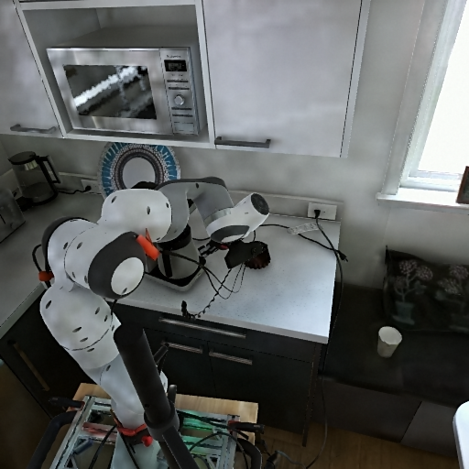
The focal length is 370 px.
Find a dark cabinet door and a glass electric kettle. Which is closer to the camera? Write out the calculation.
Dark cabinet door: pixel (232, 371), depth ≈ 153.2 cm
Glass electric kettle: pixel (36, 187), depth ≈ 184.1 cm
Depths: 153.2 < 184.1
Closer to the camera: dark cabinet door
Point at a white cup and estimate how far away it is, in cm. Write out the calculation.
Location: (385, 338)
Opposite edges: (378, 353), (394, 328)
Apparent span = √((394 − 378)² + (353 − 328)²) = 30 px
Actual span ≈ 12.6 cm
Distance = focal length × actual span / apparent span = 370 × 12.6 / 30 = 155.4 cm
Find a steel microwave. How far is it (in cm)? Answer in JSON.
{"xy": [143, 81], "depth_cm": 112.8}
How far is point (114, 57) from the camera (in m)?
1.103
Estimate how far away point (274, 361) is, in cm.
139.9
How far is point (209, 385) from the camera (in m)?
1.663
